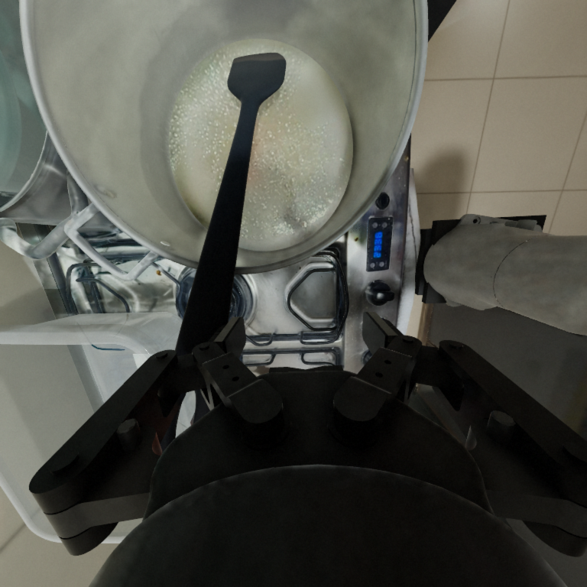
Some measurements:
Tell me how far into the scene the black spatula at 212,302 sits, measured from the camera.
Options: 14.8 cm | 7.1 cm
14.8 cm
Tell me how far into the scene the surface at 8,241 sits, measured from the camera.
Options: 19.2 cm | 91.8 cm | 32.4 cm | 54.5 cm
19.2 cm
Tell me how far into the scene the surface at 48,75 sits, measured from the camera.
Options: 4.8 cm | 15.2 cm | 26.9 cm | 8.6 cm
15.2 cm
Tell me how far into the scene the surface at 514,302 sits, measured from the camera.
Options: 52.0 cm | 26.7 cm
26.7 cm
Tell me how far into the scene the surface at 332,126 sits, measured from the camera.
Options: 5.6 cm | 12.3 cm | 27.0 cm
27.0 cm
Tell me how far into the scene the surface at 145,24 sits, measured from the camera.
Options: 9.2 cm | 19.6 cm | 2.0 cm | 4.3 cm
19.6 cm
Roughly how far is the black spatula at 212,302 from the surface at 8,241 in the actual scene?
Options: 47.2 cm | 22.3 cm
22.3 cm
